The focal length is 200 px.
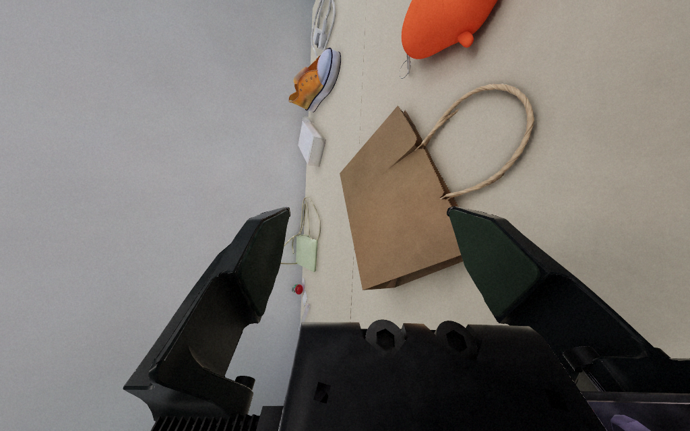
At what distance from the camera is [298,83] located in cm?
57.5

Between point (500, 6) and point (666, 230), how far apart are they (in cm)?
22.0

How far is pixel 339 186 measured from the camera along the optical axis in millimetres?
496

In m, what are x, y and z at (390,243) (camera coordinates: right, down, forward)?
(0.057, 0.035, 0.251)

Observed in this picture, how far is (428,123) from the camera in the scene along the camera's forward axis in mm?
258

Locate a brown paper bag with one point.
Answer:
(384, 184)

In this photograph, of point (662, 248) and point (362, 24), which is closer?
point (662, 248)

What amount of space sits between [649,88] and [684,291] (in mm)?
116

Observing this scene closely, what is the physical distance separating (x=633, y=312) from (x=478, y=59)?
0.776 feet

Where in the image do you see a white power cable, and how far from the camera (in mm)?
(322, 45), 596 mm

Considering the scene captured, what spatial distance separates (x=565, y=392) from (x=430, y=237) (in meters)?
0.204

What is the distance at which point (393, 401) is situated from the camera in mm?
22

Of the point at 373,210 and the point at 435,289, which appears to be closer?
the point at 435,289

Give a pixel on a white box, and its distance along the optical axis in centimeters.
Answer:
(313, 141), 57.0 centimeters

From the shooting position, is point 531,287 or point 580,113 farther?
point 580,113

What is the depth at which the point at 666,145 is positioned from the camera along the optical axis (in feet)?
0.368

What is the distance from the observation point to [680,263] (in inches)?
4.24

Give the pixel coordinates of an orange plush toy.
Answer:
(420, 38)

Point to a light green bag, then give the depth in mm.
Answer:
(304,254), 688 mm

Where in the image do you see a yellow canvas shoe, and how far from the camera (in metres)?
[307, 81], 0.565 metres

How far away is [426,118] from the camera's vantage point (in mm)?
261

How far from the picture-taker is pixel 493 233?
7.5cm

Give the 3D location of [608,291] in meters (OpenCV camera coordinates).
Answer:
(0.170, 0.049, 0.129)
